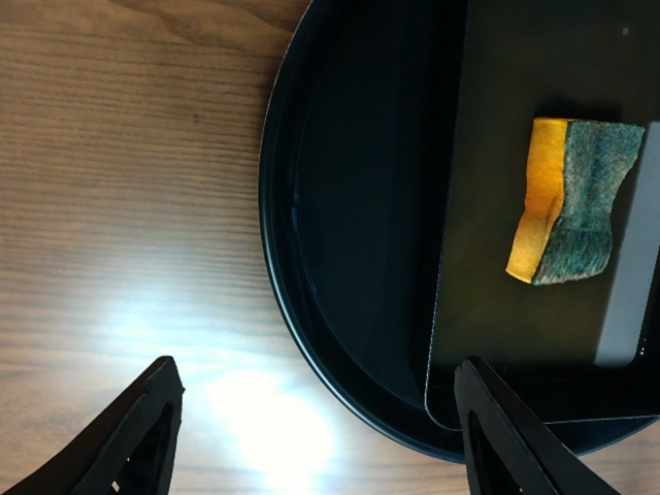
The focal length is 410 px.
Euclidean distance to the surface at <617, 119> from fingertips	247 millimeters
forward reach from the gripper tips to the surface at <242, 126>	149 millimeters
the surface at <242, 126> side relative to gripper (left/right)	left
the surface at <56, 240> horizontal side vs hand	left
the surface at <56, 240> approach depth from the gripper tips	108 millimeters
